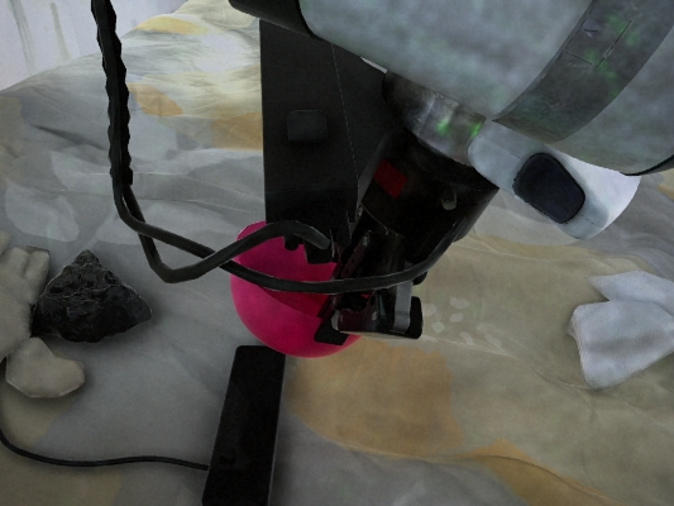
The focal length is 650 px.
Estimate the real-world distance between the crumpled white napkin at (x=612, y=357) and the black power brick at (x=251, y=380).
(A) 21.9 cm
(B) 30.8 cm
Answer: (B) 30.8 cm
What's the distance from my viewpoint to the black power brick at (x=251, y=380)?
(A) 53.2 cm
(B) 26.9 cm
Answer: (A) 53.2 cm
What's the z-distance of the point at (x=608, y=67) from the camera?
(A) 16.2 cm
(B) 58.3 cm
(C) 30.8 cm
(D) 8.6 cm
Answer: (A) 16.2 cm
